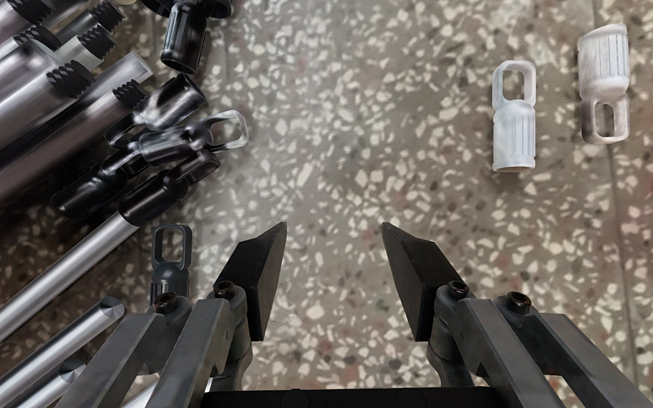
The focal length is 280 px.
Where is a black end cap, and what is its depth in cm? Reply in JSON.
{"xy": [167, 277], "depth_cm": 21.7}
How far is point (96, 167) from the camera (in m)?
0.224
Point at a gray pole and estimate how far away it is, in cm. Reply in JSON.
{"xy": [42, 296], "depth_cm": 22.9}
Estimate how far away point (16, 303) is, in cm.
22.7
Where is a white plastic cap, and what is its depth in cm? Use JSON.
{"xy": [604, 74], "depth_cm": 20.9}
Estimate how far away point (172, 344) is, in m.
0.064
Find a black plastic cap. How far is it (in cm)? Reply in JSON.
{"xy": [147, 195], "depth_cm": 21.9}
